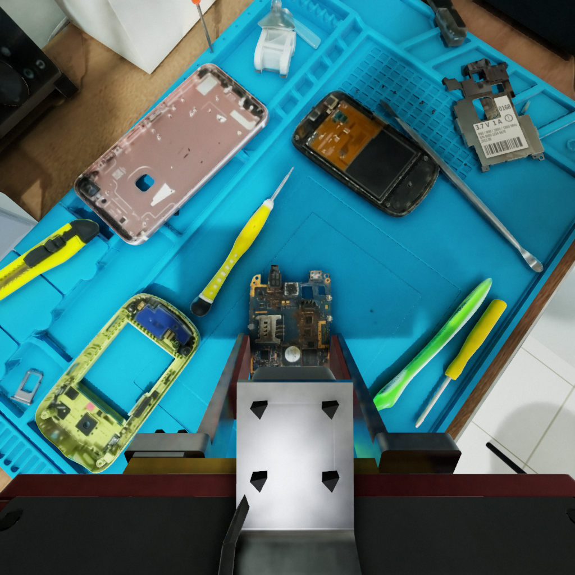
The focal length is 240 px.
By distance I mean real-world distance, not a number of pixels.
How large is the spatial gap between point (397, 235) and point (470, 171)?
77mm

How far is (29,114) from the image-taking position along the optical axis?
193 millimetres

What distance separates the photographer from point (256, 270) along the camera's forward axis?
174mm

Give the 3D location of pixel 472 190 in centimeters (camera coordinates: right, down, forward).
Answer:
(14.0, -7.3, 18.1)

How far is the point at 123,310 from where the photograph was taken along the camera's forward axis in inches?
6.44

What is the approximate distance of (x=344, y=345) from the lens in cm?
13.9

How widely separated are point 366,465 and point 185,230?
17.4 cm

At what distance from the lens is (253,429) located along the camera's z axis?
5.6 centimetres

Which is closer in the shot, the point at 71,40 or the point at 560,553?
the point at 560,553

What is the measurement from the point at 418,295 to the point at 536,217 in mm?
109

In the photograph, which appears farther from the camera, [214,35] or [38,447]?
[214,35]

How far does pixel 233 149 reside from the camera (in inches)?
6.89

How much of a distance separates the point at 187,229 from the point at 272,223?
0.202ft

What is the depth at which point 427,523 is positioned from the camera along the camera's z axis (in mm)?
58

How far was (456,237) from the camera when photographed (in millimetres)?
177

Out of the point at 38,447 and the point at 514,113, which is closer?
the point at 38,447

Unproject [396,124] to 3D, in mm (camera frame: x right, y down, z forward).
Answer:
(86, -129, 189)
